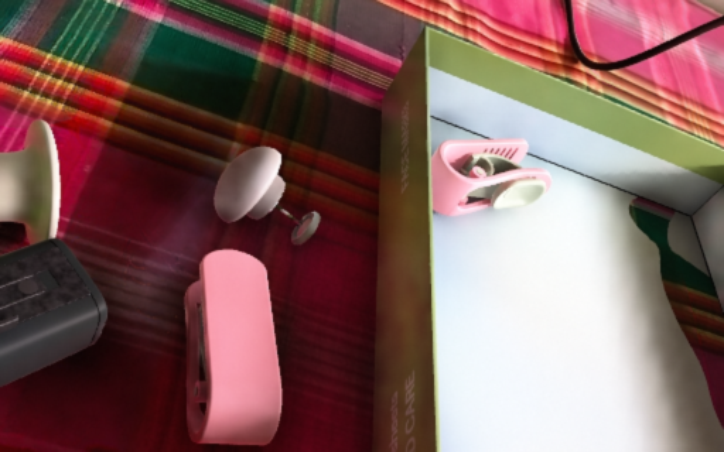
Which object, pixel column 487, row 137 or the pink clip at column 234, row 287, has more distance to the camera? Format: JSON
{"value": "pixel column 487, row 137"}
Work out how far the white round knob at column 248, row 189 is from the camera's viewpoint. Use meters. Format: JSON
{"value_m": 0.248}
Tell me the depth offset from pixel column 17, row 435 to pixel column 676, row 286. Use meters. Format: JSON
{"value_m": 0.144}
